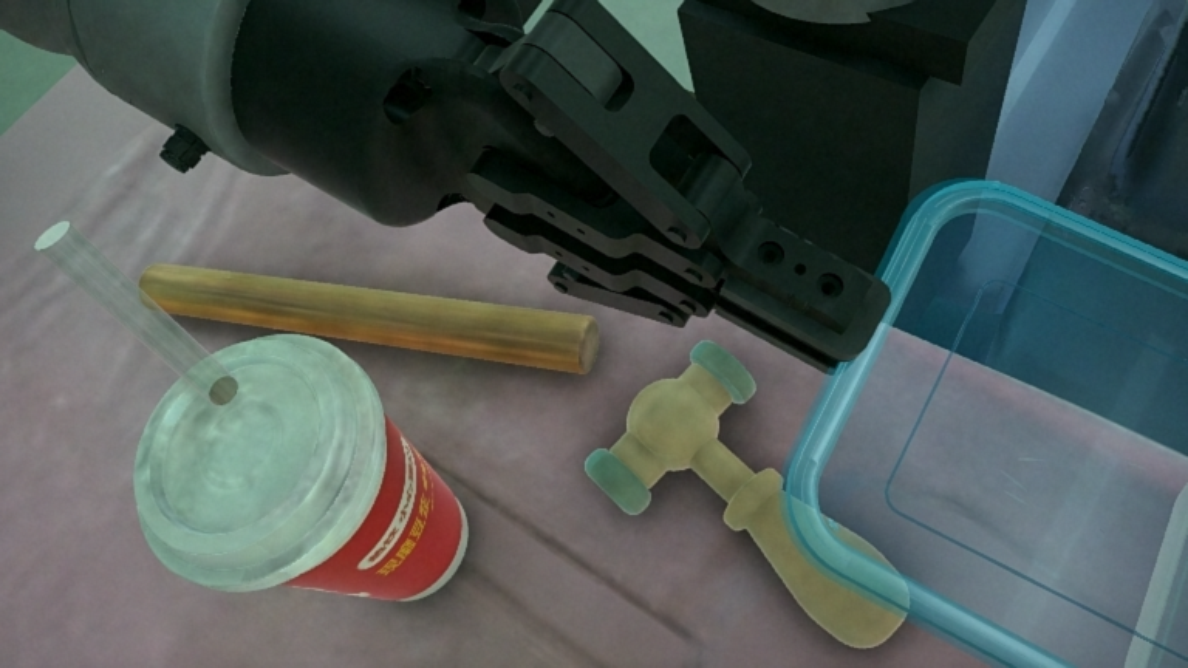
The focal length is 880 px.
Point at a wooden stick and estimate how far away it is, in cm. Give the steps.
Pixel: (447, 330)
Edge pixels: (364, 341), (372, 289)
Size in the image = sqrt((372 - 364)**2 + (341 - 289)**2) = 53 px
Physical size ~ 2.5 cm
Depth = focal length * physical size / size in the image = 880 * 2.5 / 53 = 41.5 cm
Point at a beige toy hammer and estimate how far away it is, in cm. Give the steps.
Pixel: (658, 436)
Edge pixels: (638, 394), (884, 640)
Size in the image = sqrt((884 - 638)**2 + (640 - 394)**2) = 348 px
Physical size ~ 12.2 cm
Depth = focal length * physical size / size in the image = 880 * 12.2 / 348 = 30.9 cm
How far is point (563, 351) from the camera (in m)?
0.374
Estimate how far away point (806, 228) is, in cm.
59.2
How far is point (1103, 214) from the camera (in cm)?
51.4
